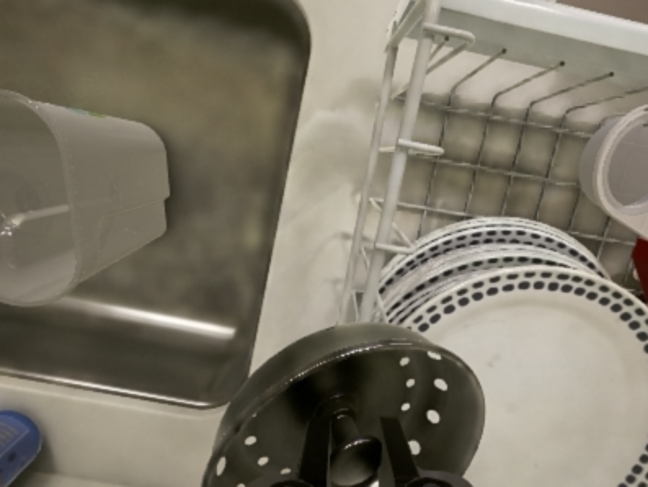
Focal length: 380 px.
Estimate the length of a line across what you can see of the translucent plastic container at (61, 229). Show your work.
Physical span ≈ 14.0 cm
Edge pixels: (37, 101), (79, 282)
Span in pixels = √((79 − 37)² + (282 − 101)²) = 186 px
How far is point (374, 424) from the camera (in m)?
0.130
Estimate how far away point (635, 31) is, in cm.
20.2
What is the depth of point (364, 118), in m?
0.340
